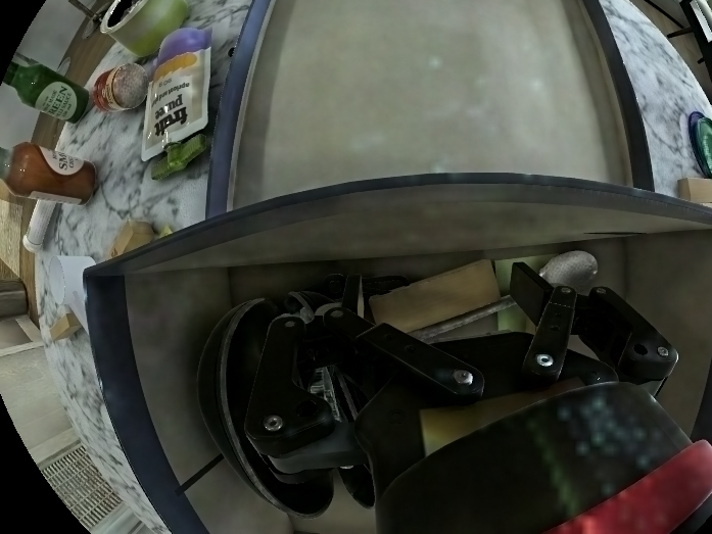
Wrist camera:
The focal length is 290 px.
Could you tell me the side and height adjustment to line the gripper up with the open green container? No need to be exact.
left 25 centimetres / up 23 centimetres
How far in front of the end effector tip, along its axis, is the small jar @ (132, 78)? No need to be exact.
approx. 6 centimetres
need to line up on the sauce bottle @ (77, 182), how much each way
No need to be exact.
left 33 centimetres / up 8 centimetres
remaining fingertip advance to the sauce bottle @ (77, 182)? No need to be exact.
approx. 3 centimetres
